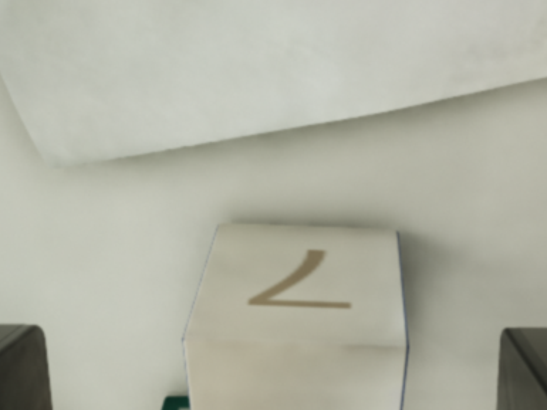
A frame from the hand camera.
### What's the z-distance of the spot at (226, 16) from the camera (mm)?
About 101 millimetres.

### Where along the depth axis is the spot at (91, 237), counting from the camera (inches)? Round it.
About 5 inches.

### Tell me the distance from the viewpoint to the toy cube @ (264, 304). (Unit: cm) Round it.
About 10 centimetres.

